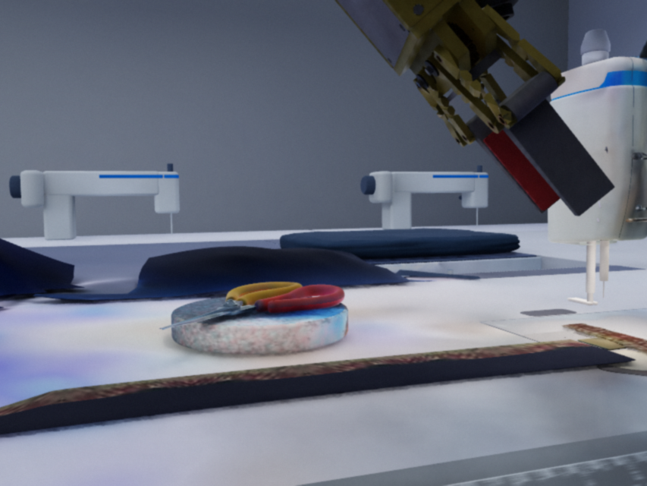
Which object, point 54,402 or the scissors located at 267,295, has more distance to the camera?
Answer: the scissors located at 267,295
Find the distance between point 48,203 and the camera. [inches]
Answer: 73.0 inches
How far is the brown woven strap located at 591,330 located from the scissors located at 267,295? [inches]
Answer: 11.0 inches
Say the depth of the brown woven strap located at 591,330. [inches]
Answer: 19.8 inches
